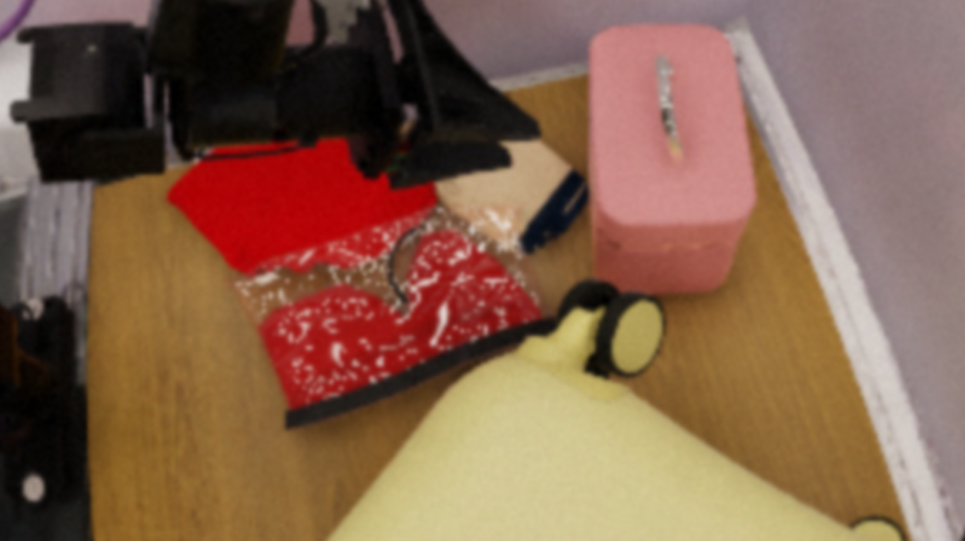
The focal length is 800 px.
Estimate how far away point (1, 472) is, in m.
0.61
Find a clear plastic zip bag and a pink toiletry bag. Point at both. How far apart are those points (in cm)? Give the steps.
Clear plastic zip bag: at (368, 337), depth: about 65.2 cm
Pink toiletry bag: at (684, 183), depth: about 59.4 cm
Difference in the image plane: about 28.6 cm
Depth difference = 65.2 - 59.4 = 5.8 cm
Straight-line distance = sqrt(difference in the image plane^2 + depth difference^2) = sqrt(28.6^2 + 5.8^2) = 29.2 cm
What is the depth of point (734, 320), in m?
0.68
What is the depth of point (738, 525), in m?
0.39
